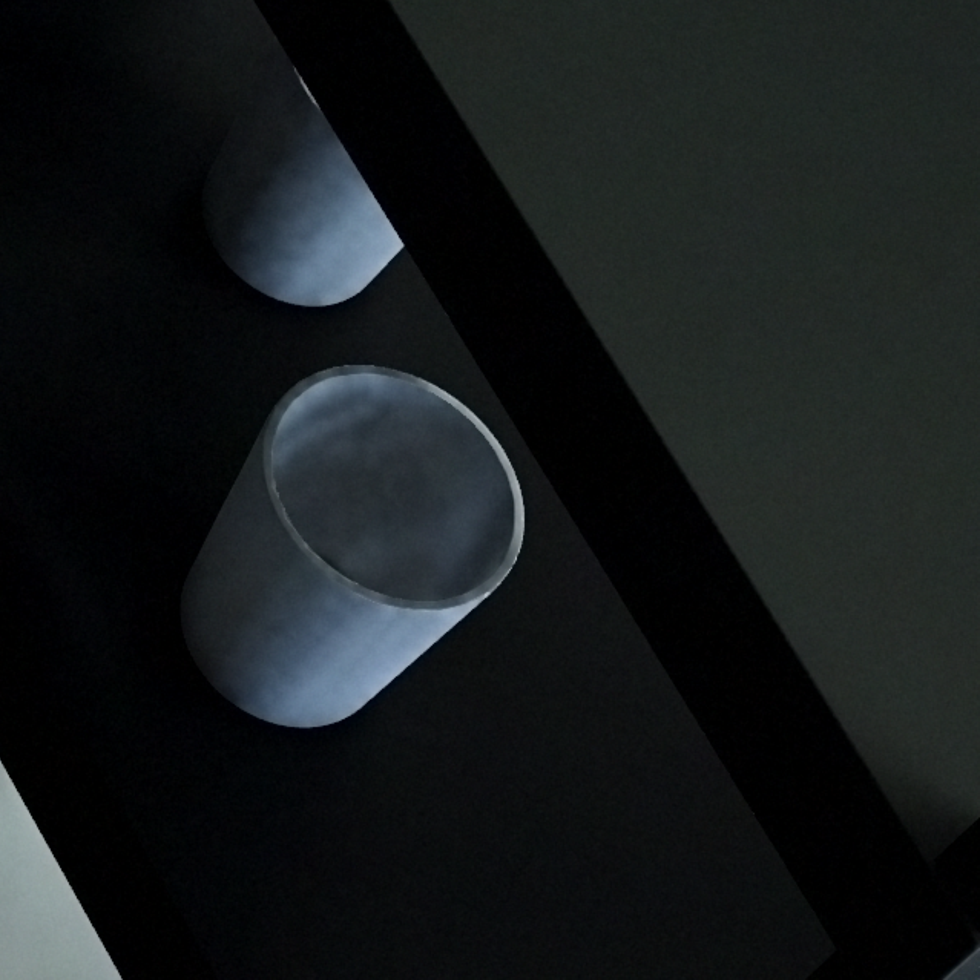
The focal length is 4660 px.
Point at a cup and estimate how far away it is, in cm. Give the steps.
Position in the image: (339, 522)
Opposite edges: (204, 676), (470, 411)
Size in the image = sqrt((470 - 204)^2 + (676 - 411)^2) = 375 px
Physical size ≈ 12.1 cm
Distance from the camera = focal length * physical size / size in the image = 4660 * 12.1 / 375 = 150.4 cm
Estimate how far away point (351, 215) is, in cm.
155.4
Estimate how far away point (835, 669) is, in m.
1.190
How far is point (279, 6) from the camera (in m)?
1.304
